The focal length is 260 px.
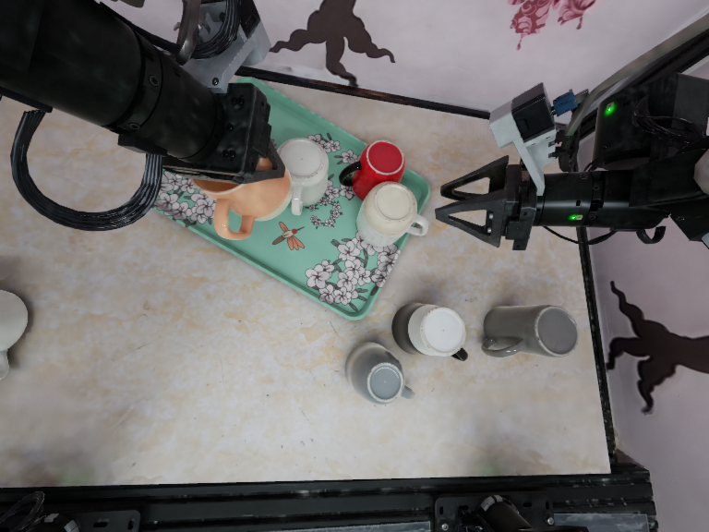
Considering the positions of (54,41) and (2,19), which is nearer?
(2,19)

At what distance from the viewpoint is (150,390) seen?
0.390 meters

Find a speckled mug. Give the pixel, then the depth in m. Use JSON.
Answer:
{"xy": [390, 220], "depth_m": 0.394}

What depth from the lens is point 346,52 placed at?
20.30 inches

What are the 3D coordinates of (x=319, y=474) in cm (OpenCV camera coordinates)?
(-5.3, 31.9, 40.2)

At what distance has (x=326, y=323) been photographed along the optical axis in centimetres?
44.8

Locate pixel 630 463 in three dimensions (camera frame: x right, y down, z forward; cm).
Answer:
(53.3, 38.1, 50.7)

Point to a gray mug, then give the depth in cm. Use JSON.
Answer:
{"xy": [525, 336], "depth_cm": 39.2}

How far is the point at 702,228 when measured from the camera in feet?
0.616

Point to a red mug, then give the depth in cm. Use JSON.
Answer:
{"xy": [381, 163], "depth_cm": 42.7}

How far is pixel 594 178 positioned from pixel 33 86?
16.40 inches

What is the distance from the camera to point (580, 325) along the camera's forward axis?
1.707ft

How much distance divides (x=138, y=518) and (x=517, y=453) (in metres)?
0.574

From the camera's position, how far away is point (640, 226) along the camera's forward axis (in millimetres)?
256

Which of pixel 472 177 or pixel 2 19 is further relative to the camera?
pixel 472 177

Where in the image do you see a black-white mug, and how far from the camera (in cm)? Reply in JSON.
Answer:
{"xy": [415, 326], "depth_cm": 37.9}

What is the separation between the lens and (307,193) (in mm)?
433

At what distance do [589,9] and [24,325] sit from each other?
3.303 feet

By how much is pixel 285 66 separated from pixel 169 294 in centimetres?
50.1

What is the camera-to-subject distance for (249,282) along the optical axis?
443 millimetres
